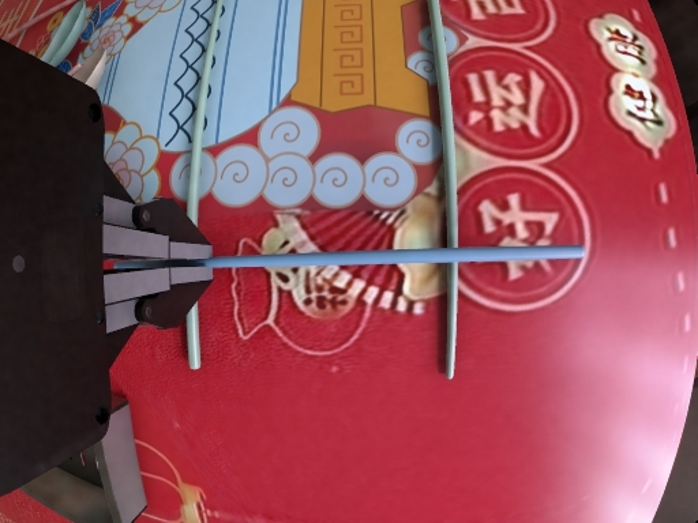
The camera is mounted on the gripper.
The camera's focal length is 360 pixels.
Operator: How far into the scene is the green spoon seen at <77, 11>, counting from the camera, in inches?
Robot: ~6.8in
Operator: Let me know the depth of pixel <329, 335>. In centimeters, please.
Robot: ~17.1cm
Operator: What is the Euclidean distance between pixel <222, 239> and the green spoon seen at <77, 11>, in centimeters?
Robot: ~23.4cm
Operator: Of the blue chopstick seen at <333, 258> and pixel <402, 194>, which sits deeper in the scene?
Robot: Pixel <402, 194>
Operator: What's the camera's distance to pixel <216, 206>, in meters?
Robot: ~0.176m
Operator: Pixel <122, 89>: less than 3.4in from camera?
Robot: No
